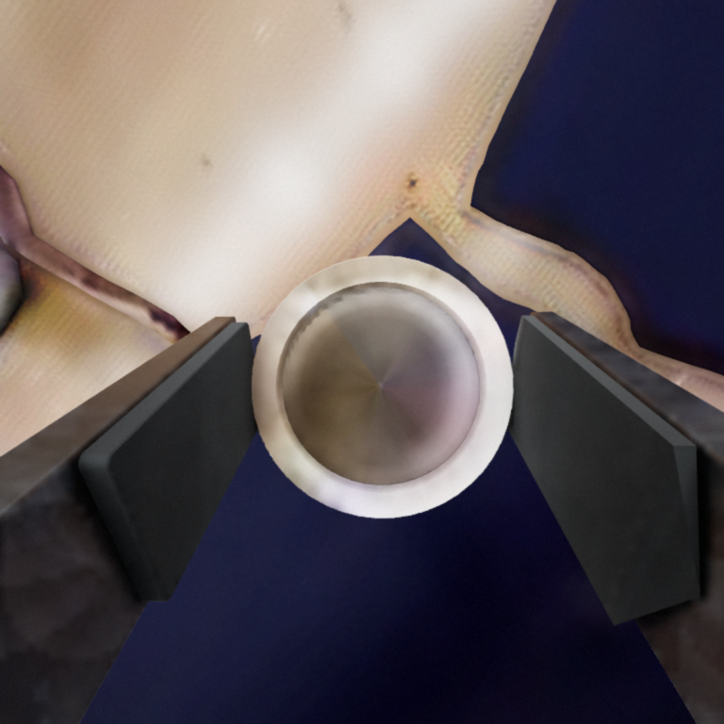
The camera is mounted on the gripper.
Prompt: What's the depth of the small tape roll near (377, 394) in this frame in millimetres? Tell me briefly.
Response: Somewhere near 73 millimetres.

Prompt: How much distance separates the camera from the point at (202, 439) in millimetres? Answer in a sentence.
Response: It's roughly 52 millimetres from the lens.

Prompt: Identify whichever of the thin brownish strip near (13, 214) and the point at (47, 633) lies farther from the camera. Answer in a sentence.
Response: The more distant is the thin brownish strip near (13, 214).

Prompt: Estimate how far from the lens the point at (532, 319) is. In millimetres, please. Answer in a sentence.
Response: I'd estimate 64 millimetres.

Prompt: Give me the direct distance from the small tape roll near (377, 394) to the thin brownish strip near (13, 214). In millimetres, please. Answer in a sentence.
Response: That's roughly 270 millimetres.

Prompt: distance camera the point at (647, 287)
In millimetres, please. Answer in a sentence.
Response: I'd say 195 millimetres.

